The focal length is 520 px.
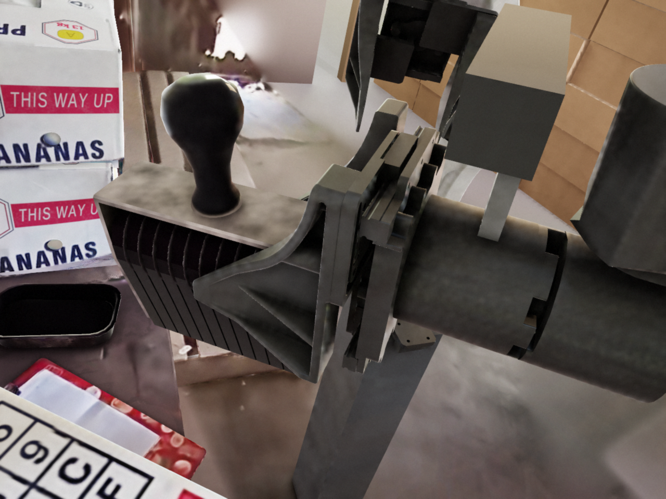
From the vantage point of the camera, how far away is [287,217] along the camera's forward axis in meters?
0.25

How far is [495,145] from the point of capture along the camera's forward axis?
0.467ft

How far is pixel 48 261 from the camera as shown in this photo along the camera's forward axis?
3.453ft

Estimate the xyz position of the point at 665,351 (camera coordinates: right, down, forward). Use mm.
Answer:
(116, 36, 182)

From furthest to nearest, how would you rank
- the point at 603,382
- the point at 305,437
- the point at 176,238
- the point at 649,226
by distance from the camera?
the point at 305,437 > the point at 176,238 > the point at 603,382 > the point at 649,226

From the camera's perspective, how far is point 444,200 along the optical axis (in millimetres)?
217

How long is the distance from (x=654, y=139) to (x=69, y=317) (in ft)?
3.34

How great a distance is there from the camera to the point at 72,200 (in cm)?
99.9

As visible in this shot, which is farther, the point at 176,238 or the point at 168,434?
the point at 168,434

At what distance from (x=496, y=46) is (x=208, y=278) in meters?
0.16

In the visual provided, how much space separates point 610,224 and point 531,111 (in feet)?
0.19

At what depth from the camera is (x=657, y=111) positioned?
14.6 centimetres

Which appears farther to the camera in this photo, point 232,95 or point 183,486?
point 183,486

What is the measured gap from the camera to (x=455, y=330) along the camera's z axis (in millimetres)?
210

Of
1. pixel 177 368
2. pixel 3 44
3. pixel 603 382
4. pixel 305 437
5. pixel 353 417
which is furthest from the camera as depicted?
pixel 177 368

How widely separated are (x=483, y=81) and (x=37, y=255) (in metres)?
1.10

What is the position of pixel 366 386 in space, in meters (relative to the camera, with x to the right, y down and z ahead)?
(0.064, 0.262, 0.994)

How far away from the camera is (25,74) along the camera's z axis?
0.83 m

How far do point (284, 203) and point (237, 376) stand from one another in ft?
4.97

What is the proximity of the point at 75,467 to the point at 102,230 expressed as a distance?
2.866ft

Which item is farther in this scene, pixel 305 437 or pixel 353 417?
pixel 305 437

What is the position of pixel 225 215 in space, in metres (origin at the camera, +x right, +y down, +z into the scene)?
(-0.051, -0.016, 0.247)

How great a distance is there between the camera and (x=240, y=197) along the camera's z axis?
25.3 centimetres
